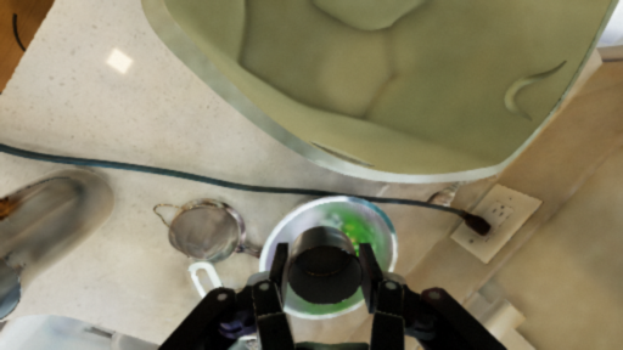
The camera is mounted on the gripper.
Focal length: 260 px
### how far away is the power cord plug at pixel (470, 220) from the camera in this shot
A) 418 mm B) 206 mm
A

### Is the small strainer at pixel (202, 241) further away from the camera than the steel pot at pixel (208, 264)?
A) No B) Yes
B

### Please tell me the depth of point (123, 156) as seen from the camera.
A) 230 mm B) 689 mm C) 332 mm D) 478 mm
C

### In this image, which is closer: point (265, 247) or point (195, 26)?
A) point (265, 247) B) point (195, 26)
B

### Could you estimate how far point (209, 131) is from the camera?
A) 345 mm B) 208 mm C) 126 mm D) 76 mm
A

### Estimate how far from the lens point (185, 117) is.
A) 152 mm B) 729 mm C) 333 mm
C

### how far away is point (420, 133) from the camera in this shot
A) 148 mm B) 78 mm C) 534 mm D) 281 mm
D

### Where along the depth axis is point (107, 74), counting from the camera?
A) 161 mm B) 300 mm
B

